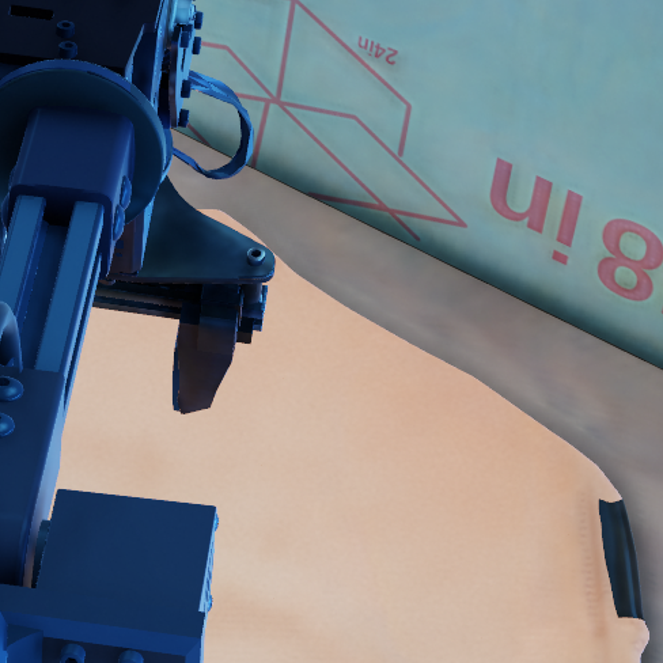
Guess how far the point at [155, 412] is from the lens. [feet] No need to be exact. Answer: Depth: 4 feet.
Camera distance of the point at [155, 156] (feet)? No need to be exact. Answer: Close to 3 feet.
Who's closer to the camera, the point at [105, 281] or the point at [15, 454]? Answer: Pretty sure it's the point at [15, 454].
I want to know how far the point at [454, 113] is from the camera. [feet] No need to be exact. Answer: Estimated at 4 feet.
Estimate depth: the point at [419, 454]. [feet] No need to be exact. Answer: Estimated at 4 feet.
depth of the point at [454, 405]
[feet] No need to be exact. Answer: It's about 4 feet away.
